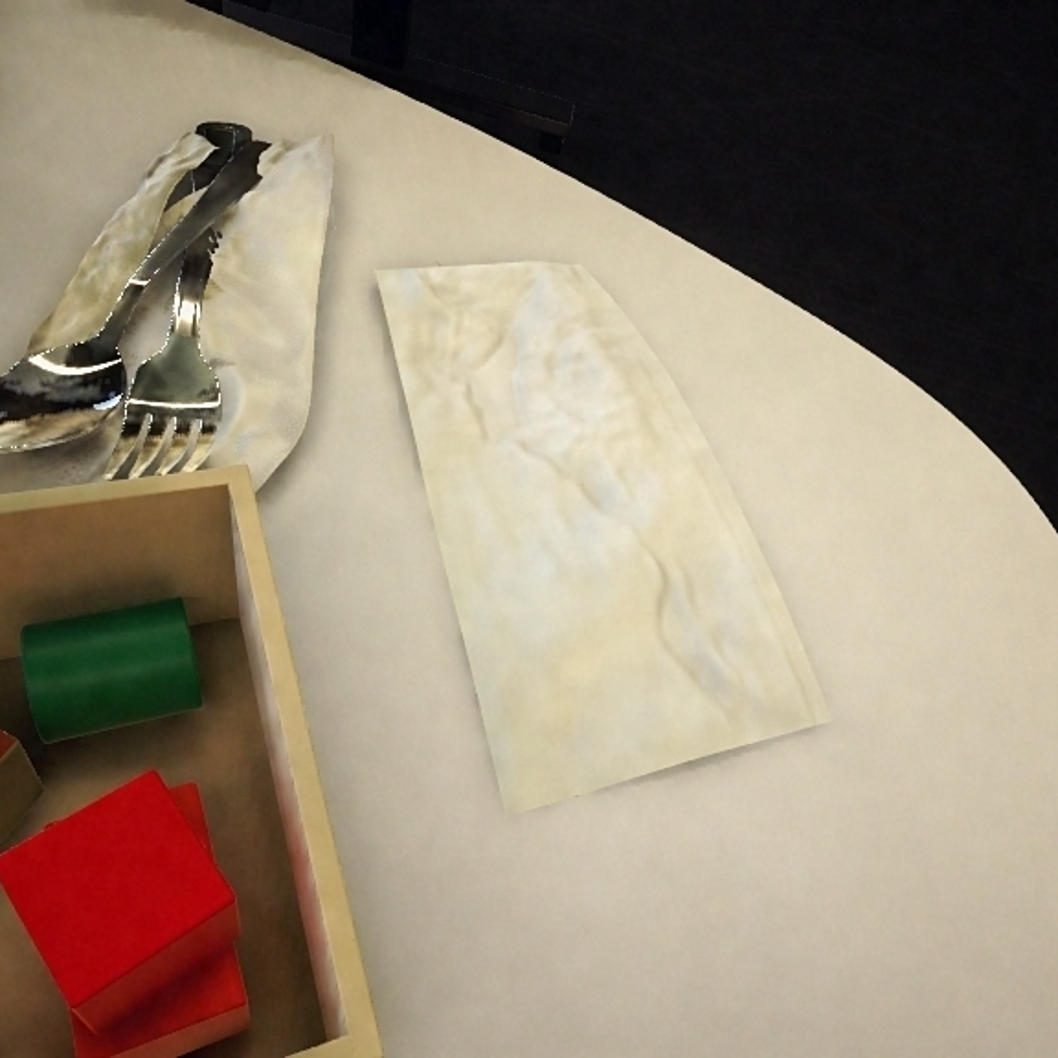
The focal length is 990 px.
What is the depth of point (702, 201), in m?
1.72
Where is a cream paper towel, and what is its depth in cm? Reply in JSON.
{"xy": [544, 524], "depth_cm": 31.6}
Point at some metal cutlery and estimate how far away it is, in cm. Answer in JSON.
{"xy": [48, 397], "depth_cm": 29.0}
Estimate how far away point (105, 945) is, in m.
0.17
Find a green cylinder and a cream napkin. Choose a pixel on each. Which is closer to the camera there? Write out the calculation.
Green cylinder: at (107, 680), depth ≈ 22.4 cm
Cream napkin: at (254, 370), depth ≈ 31.2 cm
Compare the depths: 22.4 < 31.2
Answer: green cylinder
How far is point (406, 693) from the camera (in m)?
0.27
